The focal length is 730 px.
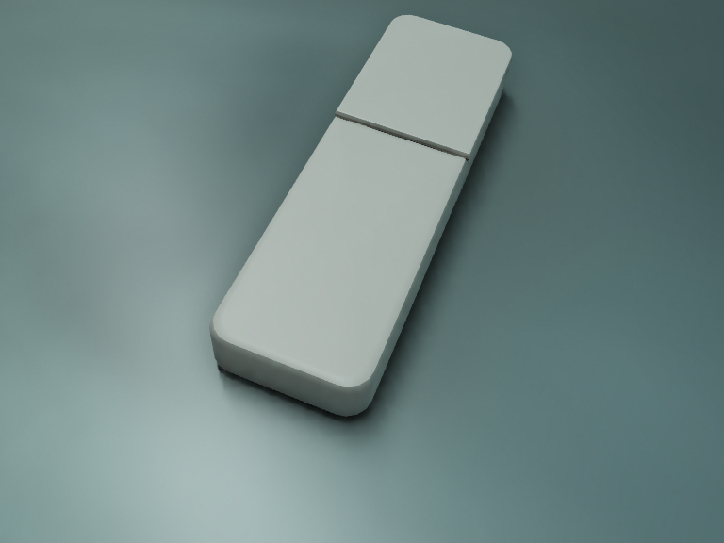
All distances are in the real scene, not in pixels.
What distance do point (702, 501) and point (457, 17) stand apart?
0.196 metres

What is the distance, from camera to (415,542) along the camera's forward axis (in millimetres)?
171

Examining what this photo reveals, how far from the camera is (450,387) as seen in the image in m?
0.194

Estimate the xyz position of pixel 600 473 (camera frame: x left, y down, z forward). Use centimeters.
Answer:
(-6.0, 5.1, 18.4)

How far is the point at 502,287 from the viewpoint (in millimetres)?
215

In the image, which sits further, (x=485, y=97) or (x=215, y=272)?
(x=485, y=97)

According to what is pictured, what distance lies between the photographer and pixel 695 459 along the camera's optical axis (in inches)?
7.39

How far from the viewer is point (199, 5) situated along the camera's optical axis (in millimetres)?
282

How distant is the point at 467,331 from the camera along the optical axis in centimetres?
20.5

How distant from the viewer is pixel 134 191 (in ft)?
0.740

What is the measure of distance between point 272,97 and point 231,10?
0.051 metres

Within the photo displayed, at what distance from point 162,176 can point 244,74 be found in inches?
2.14

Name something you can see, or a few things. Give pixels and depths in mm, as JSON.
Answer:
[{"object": "light grey rectangular block", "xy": [345, 289], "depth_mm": 188}]

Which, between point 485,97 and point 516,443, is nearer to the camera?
point 516,443

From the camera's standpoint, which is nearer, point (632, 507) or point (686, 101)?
point (632, 507)

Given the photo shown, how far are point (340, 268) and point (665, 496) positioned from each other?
9.9 centimetres

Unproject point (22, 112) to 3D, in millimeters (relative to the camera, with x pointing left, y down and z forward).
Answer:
(112, -52, 242)

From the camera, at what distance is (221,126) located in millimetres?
245
